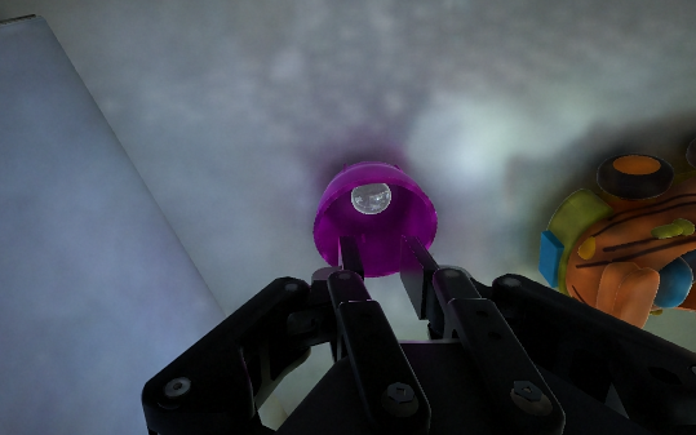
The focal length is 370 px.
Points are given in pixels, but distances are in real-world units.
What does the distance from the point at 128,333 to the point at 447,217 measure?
17.4 cm

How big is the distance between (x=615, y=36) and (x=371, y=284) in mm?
178

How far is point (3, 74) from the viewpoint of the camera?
12.0 cm

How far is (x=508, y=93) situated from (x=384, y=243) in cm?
9.7

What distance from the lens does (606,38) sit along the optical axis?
16.9 centimetres

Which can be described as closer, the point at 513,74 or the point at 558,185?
the point at 513,74

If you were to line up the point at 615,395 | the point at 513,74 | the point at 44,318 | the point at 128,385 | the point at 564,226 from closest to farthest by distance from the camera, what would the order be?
the point at 615,395 → the point at 44,318 → the point at 128,385 → the point at 513,74 → the point at 564,226

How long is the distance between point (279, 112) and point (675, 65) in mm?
185

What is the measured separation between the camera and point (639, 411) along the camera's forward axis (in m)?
0.086

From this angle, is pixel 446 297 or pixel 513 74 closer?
pixel 446 297

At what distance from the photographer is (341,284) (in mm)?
120

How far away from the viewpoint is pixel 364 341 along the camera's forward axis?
0.087 meters

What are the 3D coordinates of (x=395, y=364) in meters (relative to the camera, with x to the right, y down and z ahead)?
(0.010, 0.032, 0.080)

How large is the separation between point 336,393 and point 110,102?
0.165 m

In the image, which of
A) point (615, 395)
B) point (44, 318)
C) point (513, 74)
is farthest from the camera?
point (513, 74)

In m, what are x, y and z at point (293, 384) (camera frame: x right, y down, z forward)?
(-0.046, 0.140, 0.307)

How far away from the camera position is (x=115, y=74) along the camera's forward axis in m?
0.158

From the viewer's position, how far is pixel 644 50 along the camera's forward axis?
0.571 ft

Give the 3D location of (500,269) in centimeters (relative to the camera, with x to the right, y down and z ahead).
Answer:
(9.9, 3.4, 24.7)

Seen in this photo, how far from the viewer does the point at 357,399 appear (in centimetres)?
7.9

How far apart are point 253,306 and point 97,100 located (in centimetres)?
13.2

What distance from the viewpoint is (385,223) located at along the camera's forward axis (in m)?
0.213

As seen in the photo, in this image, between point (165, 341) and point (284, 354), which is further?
point (165, 341)
